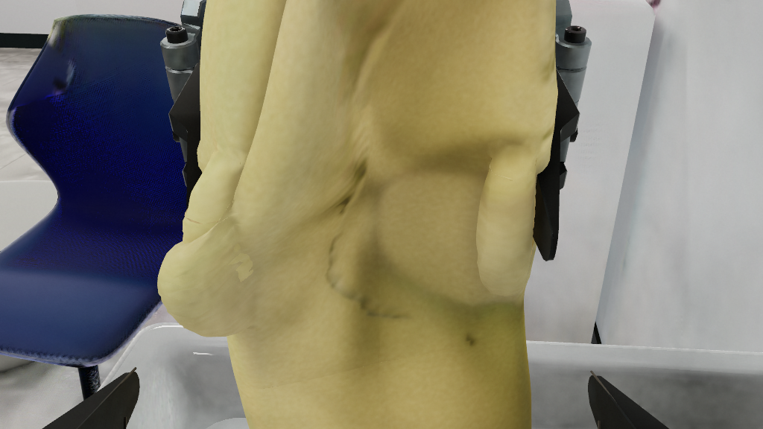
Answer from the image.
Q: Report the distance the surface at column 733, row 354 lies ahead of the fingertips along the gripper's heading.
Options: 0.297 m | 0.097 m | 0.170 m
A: 0.170 m
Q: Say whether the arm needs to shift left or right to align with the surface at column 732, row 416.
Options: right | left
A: right
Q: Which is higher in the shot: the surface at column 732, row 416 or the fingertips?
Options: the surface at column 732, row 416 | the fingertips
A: the fingertips
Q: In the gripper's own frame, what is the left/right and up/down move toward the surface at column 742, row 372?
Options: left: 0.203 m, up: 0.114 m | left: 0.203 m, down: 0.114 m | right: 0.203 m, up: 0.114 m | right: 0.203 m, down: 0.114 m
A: right: 0.203 m, down: 0.114 m
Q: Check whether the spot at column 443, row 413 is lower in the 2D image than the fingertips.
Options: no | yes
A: yes
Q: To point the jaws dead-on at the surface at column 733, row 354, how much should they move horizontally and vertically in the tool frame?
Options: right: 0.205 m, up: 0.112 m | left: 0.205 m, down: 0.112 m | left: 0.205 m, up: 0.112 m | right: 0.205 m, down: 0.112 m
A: right: 0.205 m, down: 0.112 m
